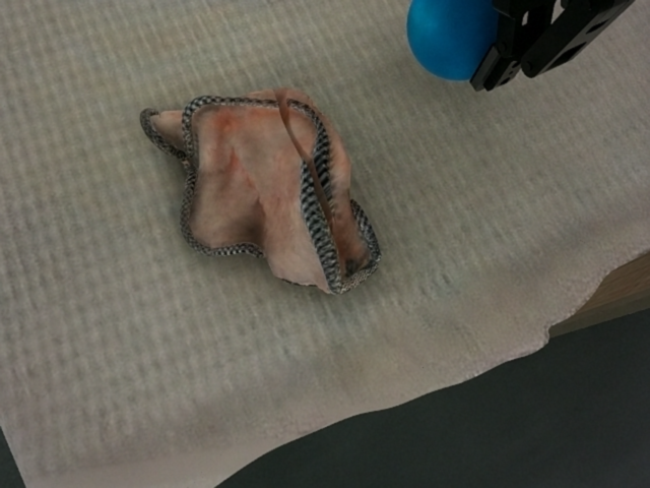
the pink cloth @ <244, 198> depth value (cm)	30.0
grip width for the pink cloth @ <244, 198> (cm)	10.1
